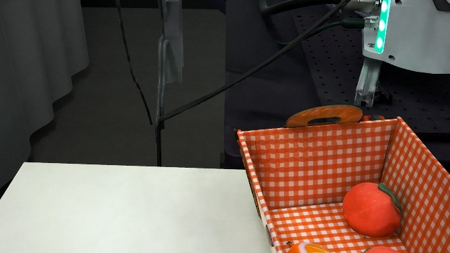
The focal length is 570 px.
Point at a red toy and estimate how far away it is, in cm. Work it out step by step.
Pixel: (377, 201)
Endpoints: (342, 210), (402, 210)
Size in the image = 402 - 342 = 60 px
True size ≈ 5.9 cm
Distance from the camera = focal length * true size / size in the image = 570 * 5.9 / 60 = 56.0 cm
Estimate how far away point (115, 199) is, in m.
0.647
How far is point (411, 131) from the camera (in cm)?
57.6
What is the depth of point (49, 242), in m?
0.586
